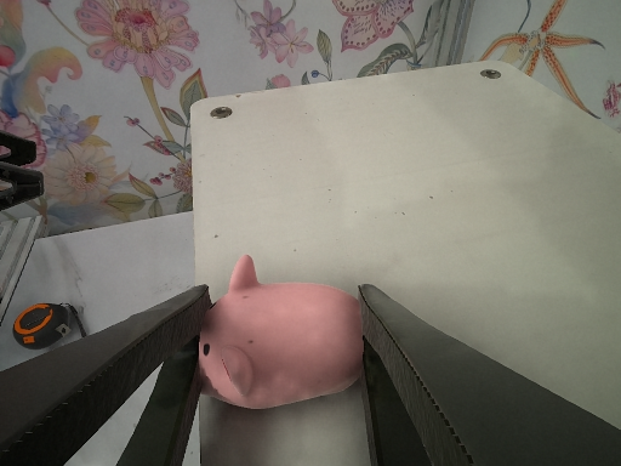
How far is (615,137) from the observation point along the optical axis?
0.557ft

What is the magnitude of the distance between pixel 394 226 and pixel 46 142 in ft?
2.147

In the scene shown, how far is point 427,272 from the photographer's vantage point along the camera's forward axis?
4.68 inches

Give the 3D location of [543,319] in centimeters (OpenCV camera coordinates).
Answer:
(6.7, 2.5, 10.6)

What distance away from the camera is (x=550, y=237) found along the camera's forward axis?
5.04 inches

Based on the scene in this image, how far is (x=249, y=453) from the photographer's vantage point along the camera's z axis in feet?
0.277

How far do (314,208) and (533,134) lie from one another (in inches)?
4.51

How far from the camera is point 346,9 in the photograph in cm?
54.2

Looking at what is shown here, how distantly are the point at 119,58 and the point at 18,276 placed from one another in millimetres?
368

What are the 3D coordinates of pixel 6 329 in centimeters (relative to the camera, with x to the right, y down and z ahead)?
(-42.0, 13.3, 50.9)

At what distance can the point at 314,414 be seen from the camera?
9.0 centimetres

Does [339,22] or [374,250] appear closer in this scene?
[374,250]

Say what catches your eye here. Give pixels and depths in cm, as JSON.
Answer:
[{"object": "pink pig toy", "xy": [245, 356], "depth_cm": 7.8}]

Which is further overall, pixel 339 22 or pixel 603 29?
pixel 339 22

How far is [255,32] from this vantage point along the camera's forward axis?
0.539 meters

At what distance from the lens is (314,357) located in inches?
3.18

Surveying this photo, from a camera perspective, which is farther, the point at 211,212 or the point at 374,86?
the point at 374,86

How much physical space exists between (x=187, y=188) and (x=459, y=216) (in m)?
0.643
